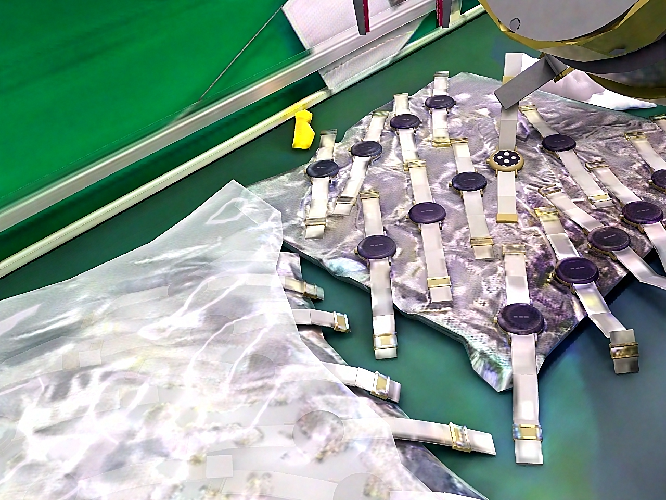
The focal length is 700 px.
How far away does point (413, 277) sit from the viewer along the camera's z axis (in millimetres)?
611

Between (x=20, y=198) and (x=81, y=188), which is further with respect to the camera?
(x=81, y=188)

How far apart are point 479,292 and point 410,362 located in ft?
0.29

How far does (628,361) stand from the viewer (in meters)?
0.52

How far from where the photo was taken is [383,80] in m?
0.98

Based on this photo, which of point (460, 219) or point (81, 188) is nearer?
point (460, 219)

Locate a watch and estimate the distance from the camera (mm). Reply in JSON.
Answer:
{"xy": [317, 222], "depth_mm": 690}

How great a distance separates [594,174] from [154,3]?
48.8 cm

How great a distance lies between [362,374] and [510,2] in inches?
13.55

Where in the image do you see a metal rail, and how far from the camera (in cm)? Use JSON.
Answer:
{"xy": [228, 100], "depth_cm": 82.7}

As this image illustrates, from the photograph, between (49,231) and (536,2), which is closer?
(536,2)

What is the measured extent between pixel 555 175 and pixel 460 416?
318mm

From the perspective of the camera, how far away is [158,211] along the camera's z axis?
30.33 inches

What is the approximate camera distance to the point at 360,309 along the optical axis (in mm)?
609

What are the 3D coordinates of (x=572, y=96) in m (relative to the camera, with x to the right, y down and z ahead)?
(0.291, -0.187, 0.855)

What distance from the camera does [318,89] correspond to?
963 millimetres

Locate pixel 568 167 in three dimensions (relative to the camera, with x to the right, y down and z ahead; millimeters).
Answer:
(242, -85, 721)

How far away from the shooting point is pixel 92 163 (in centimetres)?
72.8

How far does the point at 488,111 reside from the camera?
844 millimetres
